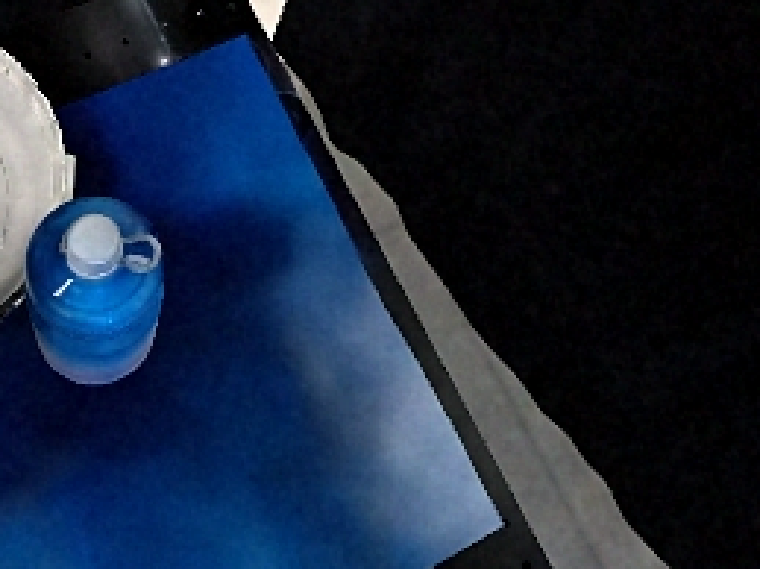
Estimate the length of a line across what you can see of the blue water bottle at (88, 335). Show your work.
Physical size ≈ 6.5 cm
Edges: (35, 339), (155, 331)
Apparent size = √((155 − 35)² + (339 − 331)²) = 120 px
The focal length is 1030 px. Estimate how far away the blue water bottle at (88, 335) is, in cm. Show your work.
Depth = focal length × physical size ÷ apparent size = 1030 × 6.5 ÷ 120 = 55.8 cm
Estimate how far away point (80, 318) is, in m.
0.50
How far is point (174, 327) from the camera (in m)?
0.69
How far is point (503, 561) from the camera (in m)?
0.67
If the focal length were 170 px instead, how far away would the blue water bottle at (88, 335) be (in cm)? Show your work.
Depth = focal length × physical size ÷ apparent size = 170 × 6.5 ÷ 120 = 9.2 cm
